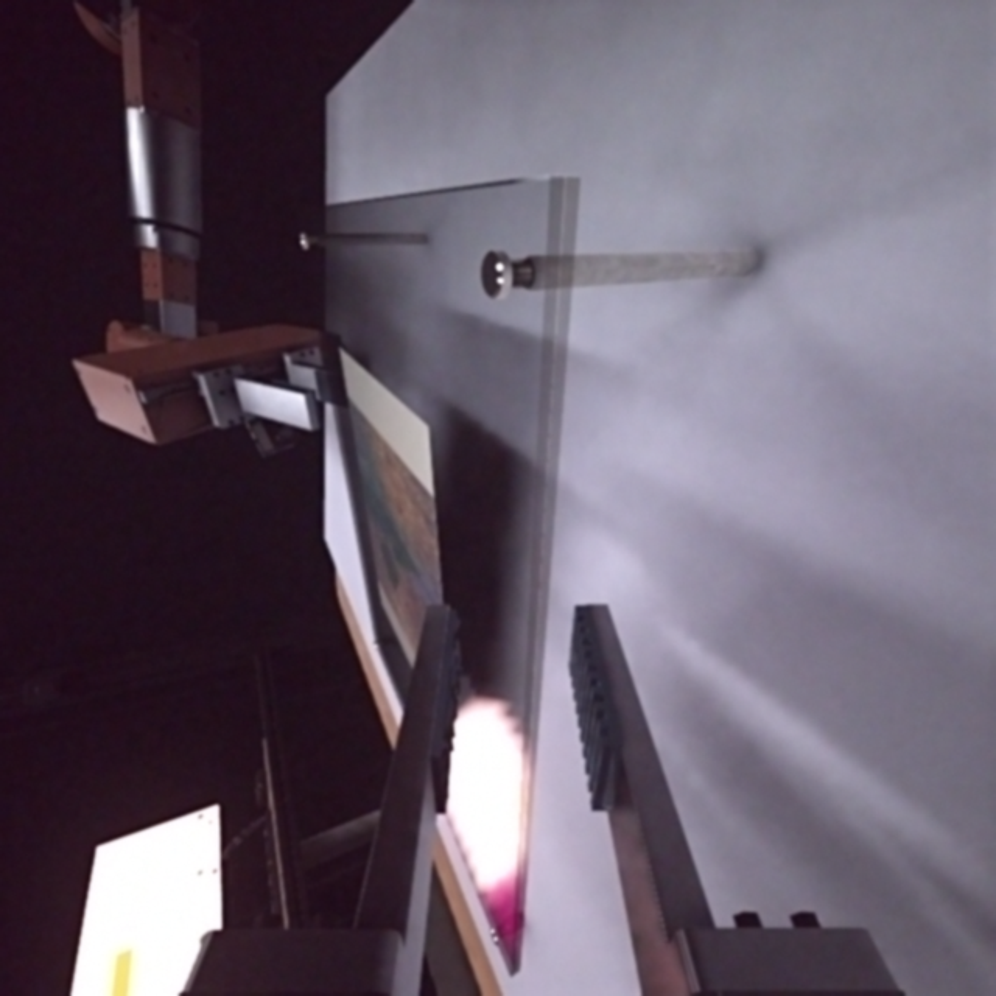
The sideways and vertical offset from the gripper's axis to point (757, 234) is 56 mm to the right and 99 mm up.
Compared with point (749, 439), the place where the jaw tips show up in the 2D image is lower.
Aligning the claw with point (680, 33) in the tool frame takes 43 mm to the right and 145 mm up.
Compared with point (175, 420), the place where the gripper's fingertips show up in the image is lower.
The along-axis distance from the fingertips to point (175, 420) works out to 193 mm.
